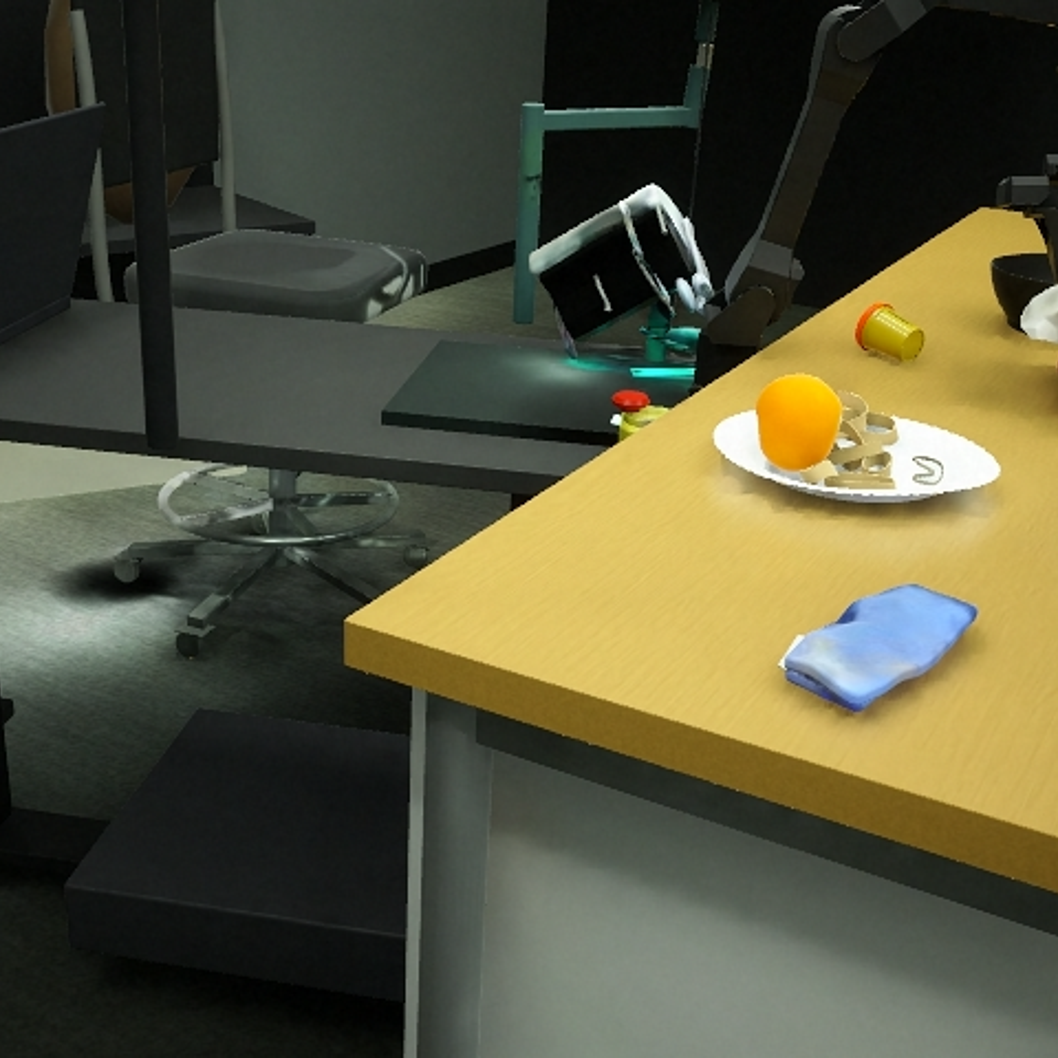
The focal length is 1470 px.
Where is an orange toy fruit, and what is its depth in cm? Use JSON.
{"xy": [807, 415], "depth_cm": 113.6}
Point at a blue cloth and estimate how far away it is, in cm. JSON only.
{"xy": [887, 649], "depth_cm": 86.6}
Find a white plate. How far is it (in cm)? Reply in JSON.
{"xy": [735, 441], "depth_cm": 120.4}
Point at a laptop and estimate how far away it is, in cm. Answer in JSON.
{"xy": [7, 281], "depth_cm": 169.5}
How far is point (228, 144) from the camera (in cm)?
289.4
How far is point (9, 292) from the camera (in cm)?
171.1
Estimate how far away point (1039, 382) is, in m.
1.456
